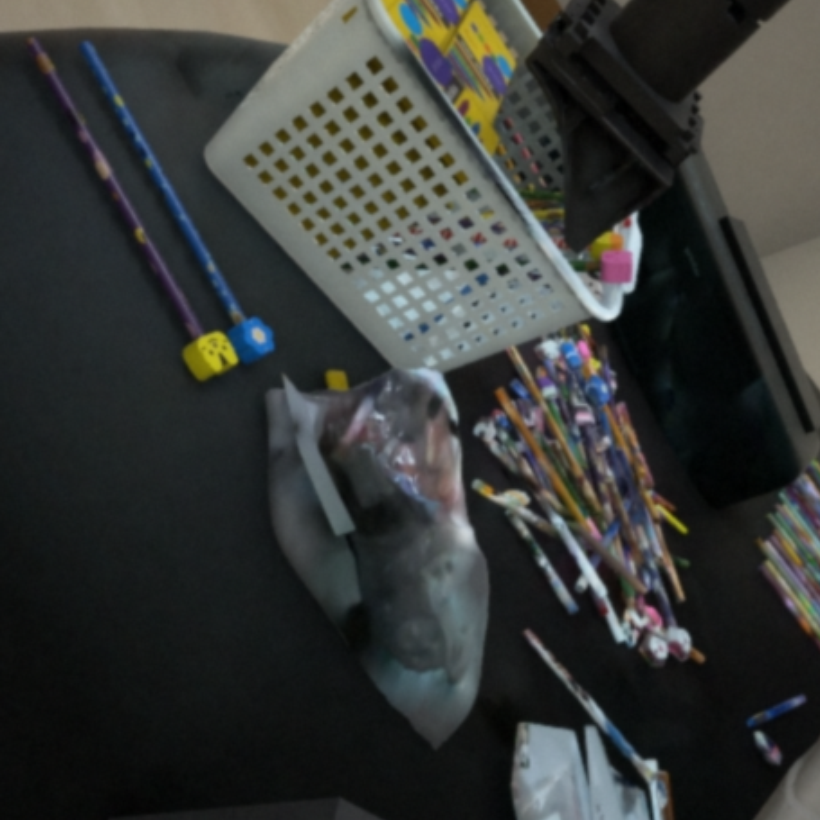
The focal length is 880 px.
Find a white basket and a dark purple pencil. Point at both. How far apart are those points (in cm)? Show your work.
White basket: pixel (316, 63), depth ≈ 46.7 cm
Dark purple pencil: pixel (204, 352), depth ≈ 46.4 cm
Difference in the image plane ≈ 16.4 cm
Depth difference = 46.7 - 46.4 = 0.3 cm
Distance = √(difference in the image plane² + depth difference²) = √(16.4² + 0.3²) = 16.4 cm
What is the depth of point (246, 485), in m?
0.475
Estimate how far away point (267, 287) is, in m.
0.545
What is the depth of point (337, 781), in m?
0.444
